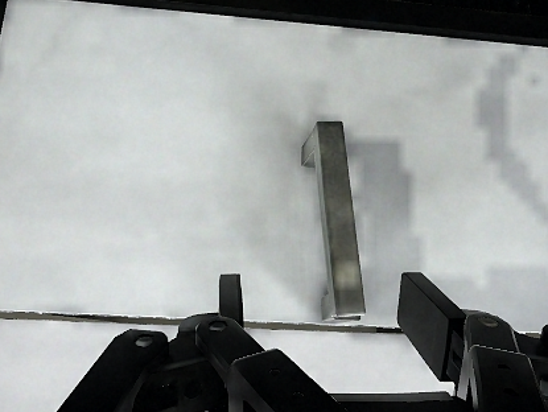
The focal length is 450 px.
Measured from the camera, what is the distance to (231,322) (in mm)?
117

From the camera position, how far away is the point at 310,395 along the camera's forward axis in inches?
3.26

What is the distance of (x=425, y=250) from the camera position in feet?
0.747

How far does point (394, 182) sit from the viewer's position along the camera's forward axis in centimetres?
23.5

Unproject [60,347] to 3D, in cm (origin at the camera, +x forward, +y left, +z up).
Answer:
(19.0, 9.4, -6.2)

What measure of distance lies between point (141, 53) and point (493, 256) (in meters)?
0.209

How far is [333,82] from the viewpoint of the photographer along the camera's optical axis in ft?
0.809

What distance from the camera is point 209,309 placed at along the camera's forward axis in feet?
0.670

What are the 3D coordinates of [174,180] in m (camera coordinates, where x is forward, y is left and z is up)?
(0.219, 0.049, 0.013)

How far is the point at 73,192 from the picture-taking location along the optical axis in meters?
0.210

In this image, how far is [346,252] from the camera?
0.188m

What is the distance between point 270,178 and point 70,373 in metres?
0.128

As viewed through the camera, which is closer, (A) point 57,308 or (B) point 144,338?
(B) point 144,338

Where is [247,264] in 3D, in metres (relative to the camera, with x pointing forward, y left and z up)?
(0.212, 0.013, -0.028)

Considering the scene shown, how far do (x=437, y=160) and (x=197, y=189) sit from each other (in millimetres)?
128

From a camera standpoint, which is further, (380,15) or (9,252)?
(380,15)

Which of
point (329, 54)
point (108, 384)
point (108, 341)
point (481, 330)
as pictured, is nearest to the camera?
point (108, 384)

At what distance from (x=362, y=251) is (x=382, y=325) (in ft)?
0.119

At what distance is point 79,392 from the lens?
0.087 meters

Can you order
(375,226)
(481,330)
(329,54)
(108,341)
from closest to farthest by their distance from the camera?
(481,330) < (108,341) < (375,226) < (329,54)

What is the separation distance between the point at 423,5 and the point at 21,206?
9.48 inches

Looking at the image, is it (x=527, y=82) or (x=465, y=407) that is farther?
(x=527, y=82)
